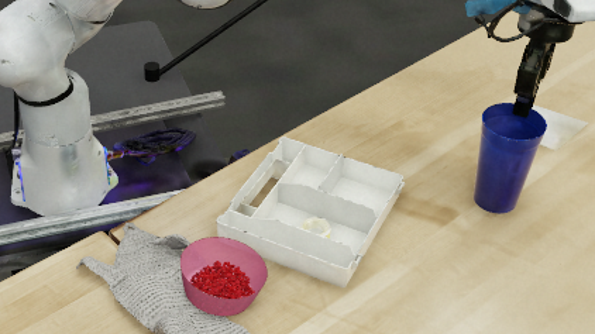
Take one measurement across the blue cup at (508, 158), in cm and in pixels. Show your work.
True span ≈ 7.5 cm
Edges: (478, 155), (532, 161)
Apparent span = √((532 - 478)² + (161 - 155)²) = 54 px
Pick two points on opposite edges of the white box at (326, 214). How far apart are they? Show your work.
True span ≈ 20.9 cm
Edges: (244, 183), (376, 233)
Apparent span = √((376 - 244)² + (233 - 183)²) = 141 px
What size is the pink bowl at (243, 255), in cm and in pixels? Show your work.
True span ≈ 11.8 cm
Edges: (181, 276), (267, 276)
Apparent span = 267 - 181 = 86 px
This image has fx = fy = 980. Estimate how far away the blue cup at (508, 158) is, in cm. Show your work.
Depth = focal length × true span / apparent span = 980 × 7.5 / 54 = 136.1 cm
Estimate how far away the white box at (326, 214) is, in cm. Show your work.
Depth = focal length × true span / apparent span = 980 × 20.9 / 141 = 145.3 cm
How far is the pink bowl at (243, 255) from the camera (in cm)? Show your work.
Depth = focal length × true span / apparent span = 980 × 11.8 / 86 = 134.5 cm
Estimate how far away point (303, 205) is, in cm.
146.0
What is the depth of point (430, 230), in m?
1.43
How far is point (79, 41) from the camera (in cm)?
146.8
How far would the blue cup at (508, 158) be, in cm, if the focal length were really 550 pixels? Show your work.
Depth = focal length × true span / apparent span = 550 × 7.5 / 54 = 76.4 cm
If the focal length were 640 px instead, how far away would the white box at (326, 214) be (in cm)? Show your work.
Depth = focal length × true span / apparent span = 640 × 20.9 / 141 = 94.9 cm
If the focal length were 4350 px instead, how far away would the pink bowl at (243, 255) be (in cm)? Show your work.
Depth = focal length × true span / apparent span = 4350 × 11.8 / 86 = 596.9 cm
